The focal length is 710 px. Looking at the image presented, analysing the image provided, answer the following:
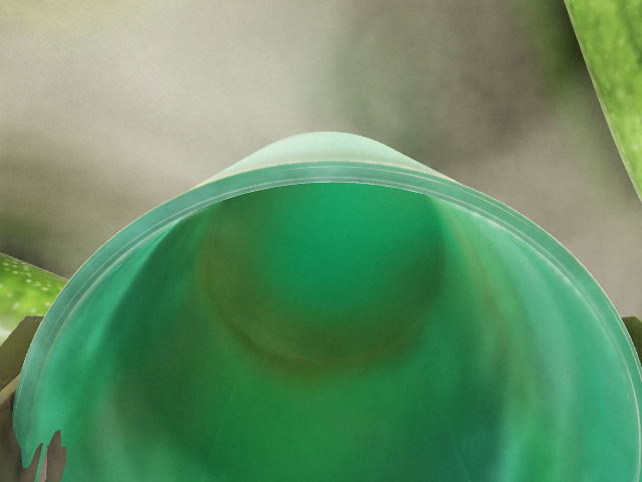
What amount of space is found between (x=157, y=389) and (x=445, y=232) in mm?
69

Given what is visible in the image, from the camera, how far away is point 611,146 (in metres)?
0.185

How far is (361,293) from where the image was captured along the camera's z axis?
0.542 ft

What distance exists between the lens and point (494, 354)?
12.8 centimetres

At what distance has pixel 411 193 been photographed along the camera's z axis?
158 millimetres

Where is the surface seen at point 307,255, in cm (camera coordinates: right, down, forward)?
(-0.3, 0.3, 16.2)

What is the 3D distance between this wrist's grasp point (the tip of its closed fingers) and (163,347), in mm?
33

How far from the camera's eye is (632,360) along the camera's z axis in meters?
0.079

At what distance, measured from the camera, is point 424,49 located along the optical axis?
0.583 ft

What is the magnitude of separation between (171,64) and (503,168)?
0.293ft

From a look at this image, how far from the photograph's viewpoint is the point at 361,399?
0.154m

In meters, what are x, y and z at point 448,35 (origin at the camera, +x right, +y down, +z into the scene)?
(0.032, -0.051, 0.177)

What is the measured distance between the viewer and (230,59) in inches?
7.04

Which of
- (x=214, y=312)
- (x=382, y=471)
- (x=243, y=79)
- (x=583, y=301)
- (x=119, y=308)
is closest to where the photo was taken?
(x=583, y=301)

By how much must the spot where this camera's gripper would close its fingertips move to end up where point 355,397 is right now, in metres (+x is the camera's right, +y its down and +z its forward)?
(0.006, 0.015, 0.041)

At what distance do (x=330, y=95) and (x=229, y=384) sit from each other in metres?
0.078

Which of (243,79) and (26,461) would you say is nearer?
(26,461)

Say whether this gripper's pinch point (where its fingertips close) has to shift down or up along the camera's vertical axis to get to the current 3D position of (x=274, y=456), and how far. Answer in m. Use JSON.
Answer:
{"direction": "down", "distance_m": 0.022}

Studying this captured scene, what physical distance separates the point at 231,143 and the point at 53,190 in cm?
4.9

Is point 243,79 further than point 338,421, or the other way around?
point 243,79

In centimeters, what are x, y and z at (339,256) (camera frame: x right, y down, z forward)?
(0.4, 0.4, 16.2)

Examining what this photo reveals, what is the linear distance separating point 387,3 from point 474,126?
0.038 meters

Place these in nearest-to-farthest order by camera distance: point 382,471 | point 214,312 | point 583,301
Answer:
point 583,301
point 382,471
point 214,312

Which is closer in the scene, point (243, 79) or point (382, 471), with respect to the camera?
point (382, 471)

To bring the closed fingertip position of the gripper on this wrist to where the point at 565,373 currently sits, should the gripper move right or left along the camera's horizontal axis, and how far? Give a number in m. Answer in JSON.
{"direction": "right", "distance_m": 0.033}

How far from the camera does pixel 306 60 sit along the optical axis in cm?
17.9
